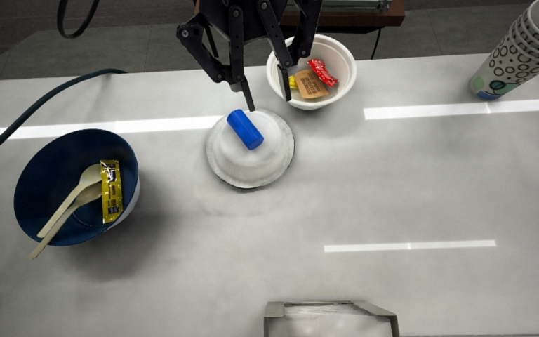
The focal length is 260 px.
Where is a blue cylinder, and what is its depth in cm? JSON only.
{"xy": [238, 125], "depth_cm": 38.9}
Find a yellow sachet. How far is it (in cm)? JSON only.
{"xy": [115, 201], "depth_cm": 41.6}
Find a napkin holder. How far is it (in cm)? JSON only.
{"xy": [274, 307], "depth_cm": 31.9}
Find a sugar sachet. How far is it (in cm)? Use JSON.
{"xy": [309, 84], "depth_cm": 47.4}
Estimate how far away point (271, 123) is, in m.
0.425
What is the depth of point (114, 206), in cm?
41.3
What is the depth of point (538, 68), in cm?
37.7
